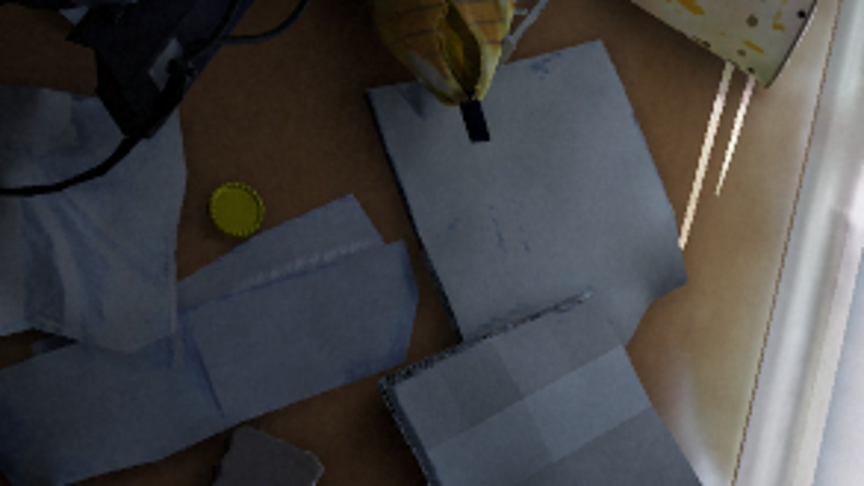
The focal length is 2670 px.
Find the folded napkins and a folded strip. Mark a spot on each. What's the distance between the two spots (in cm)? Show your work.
Folded napkins: pixel (511, 466), depth: about 155.9 cm
Folded strip: pixel (98, 390), depth: about 149.5 cm
Offset across the image: about 23.7 cm
Depth offset = 155.9 - 149.5 = 6.4 cm
Straight-line distance = sqrt(offset across the image^2 + depth offset^2) = sqrt(23.7^2 + 6.4^2) = 24.5 cm
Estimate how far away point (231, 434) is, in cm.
150.8
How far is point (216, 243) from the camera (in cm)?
156.0
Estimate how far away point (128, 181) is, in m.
1.544
